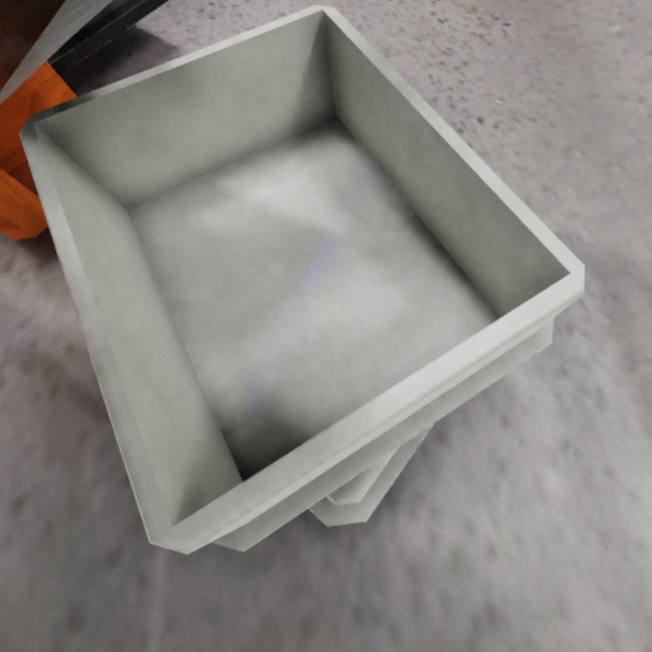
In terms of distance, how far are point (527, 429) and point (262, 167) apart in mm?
90

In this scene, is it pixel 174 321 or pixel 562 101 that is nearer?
pixel 174 321

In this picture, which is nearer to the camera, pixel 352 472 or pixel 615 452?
pixel 352 472

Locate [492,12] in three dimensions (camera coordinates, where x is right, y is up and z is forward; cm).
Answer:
(7.2, 13.3, 13.5)

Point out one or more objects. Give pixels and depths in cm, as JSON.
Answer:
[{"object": "square container", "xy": [198, 244], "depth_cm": 8.0}]

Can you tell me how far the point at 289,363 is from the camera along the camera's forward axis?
0.07 m

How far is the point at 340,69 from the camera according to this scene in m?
0.07

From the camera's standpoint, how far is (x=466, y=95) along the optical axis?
12.1cm

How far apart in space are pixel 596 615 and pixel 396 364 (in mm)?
69

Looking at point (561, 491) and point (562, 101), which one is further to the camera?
point (562, 101)

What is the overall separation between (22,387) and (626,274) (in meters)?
0.17

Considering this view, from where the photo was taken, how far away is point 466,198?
0.05 meters

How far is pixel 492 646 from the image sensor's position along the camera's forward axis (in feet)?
0.24

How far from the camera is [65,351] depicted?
0.364 feet

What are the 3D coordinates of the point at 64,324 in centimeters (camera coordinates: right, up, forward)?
(-7.2, 0.1, 11.4)

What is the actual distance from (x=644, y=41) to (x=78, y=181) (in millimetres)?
197

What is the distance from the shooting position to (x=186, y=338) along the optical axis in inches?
2.87

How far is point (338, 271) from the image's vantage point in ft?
0.24
